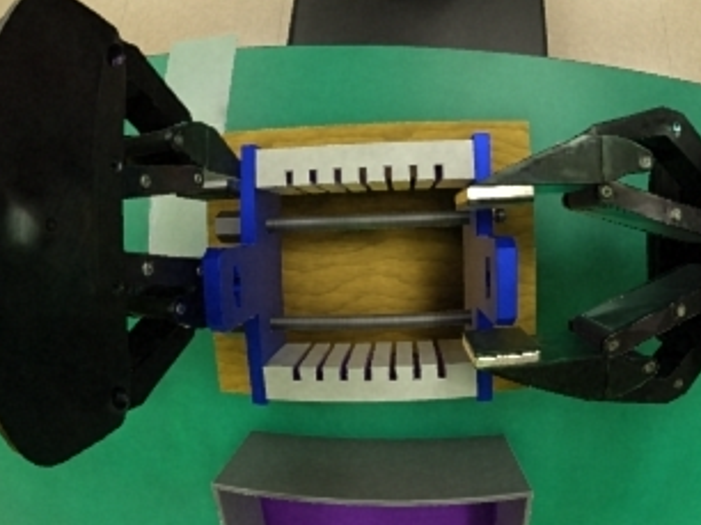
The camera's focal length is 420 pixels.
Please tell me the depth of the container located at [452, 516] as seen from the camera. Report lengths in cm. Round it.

23 centimeters.

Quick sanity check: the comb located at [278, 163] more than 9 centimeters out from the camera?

Yes.

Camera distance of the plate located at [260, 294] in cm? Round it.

16 centimeters.

